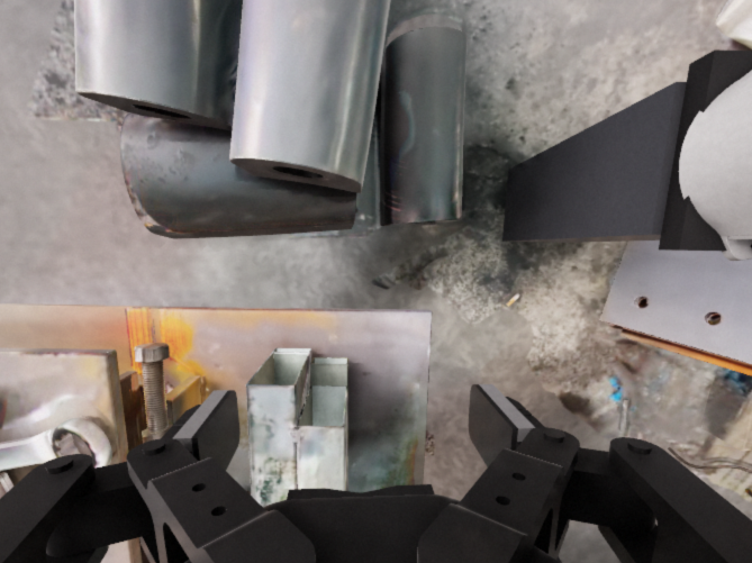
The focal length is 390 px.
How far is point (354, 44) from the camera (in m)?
0.370
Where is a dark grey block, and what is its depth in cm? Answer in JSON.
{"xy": [408, 166], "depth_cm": 65.9}
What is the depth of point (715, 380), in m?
0.889
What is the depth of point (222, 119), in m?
0.419
